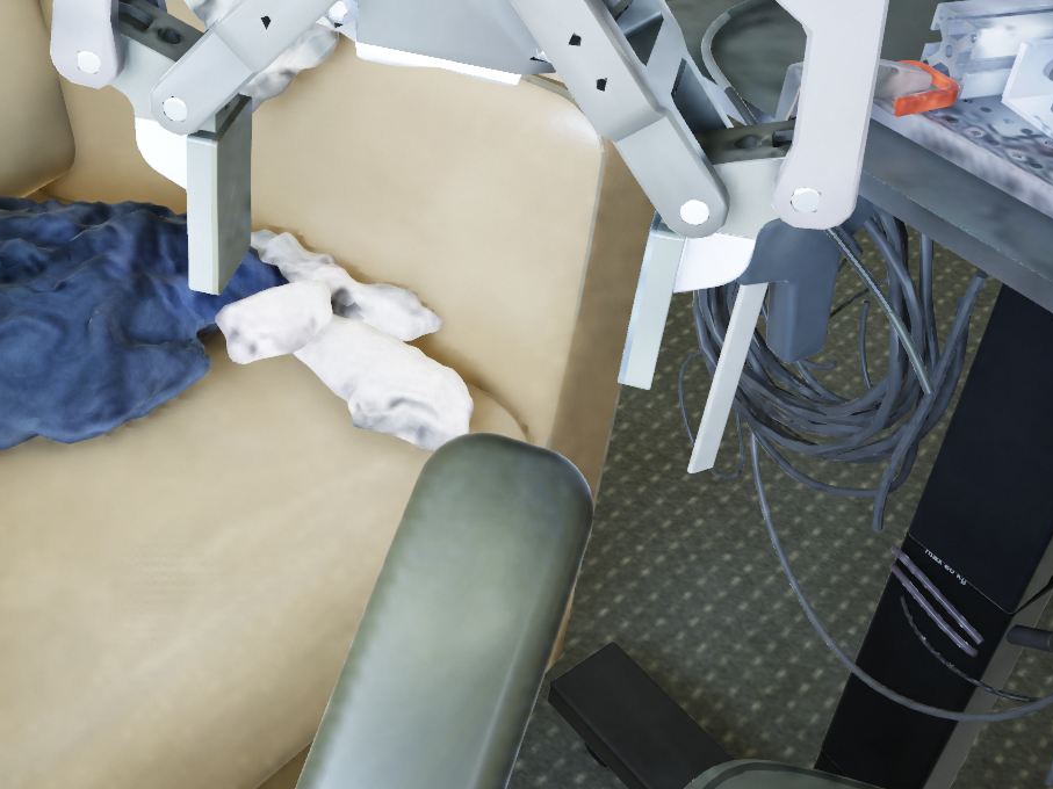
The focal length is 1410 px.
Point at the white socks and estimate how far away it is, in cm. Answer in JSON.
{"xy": [420, 393], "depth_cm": 95.2}
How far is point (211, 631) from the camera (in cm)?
84.3
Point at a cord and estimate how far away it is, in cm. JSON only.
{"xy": [906, 344], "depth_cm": 73.1}
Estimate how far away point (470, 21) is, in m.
0.246
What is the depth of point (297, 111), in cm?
102.6
